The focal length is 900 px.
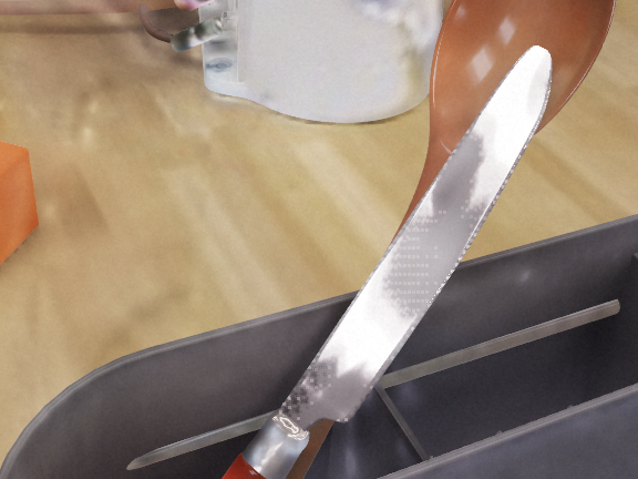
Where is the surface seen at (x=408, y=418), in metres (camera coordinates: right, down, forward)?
(0.027, 0.054, 0.274)

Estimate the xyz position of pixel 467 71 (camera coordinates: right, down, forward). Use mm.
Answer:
(39, -43, 234)

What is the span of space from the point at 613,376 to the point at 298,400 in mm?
127

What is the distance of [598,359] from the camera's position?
0.303 metres

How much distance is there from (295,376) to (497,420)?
9.2cm

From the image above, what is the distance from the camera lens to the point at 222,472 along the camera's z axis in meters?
0.248

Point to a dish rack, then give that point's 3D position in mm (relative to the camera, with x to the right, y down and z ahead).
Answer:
(446, 359), at (37, 35, 263)

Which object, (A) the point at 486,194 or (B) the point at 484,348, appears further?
(B) the point at 484,348

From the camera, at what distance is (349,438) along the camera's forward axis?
0.816ft

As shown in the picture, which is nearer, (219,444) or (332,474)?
(219,444)

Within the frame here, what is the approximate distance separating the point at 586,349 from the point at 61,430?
0.175 meters

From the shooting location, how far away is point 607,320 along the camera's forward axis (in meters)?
0.293

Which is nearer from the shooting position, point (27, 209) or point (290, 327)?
point (290, 327)

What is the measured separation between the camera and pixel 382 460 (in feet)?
0.759

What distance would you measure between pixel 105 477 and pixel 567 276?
143 mm

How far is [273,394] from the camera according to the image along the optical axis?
0.238 metres

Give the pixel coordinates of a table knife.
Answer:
[505,131]

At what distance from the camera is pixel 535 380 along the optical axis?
0.966ft

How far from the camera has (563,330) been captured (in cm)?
28.2
